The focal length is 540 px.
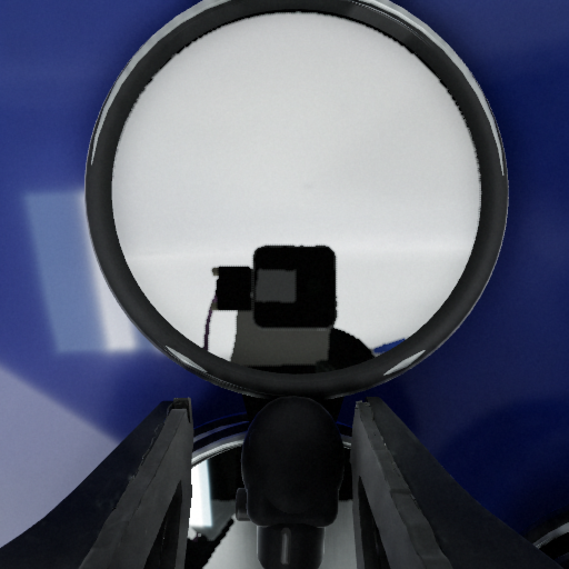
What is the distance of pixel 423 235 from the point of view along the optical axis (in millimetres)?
102

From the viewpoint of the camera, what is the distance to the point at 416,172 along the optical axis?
0.103 meters

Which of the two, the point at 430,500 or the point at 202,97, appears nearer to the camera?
the point at 430,500

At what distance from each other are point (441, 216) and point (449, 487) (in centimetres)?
5.4

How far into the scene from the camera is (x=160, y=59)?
4.06 inches

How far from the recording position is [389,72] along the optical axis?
0.343 feet

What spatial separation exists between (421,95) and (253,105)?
3.3cm

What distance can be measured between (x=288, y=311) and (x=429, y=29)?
0.060 meters

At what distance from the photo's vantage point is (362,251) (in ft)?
0.332

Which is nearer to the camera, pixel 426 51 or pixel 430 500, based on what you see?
pixel 430 500

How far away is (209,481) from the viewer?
11.6 cm

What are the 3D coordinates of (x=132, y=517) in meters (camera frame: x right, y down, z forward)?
(-0.017, 0.026, 0.060)

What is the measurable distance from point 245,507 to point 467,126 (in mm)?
84

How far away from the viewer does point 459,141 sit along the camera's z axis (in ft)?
0.342

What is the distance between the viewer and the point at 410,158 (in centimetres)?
10.3

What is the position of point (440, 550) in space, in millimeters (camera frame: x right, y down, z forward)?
(16, 27, 54)
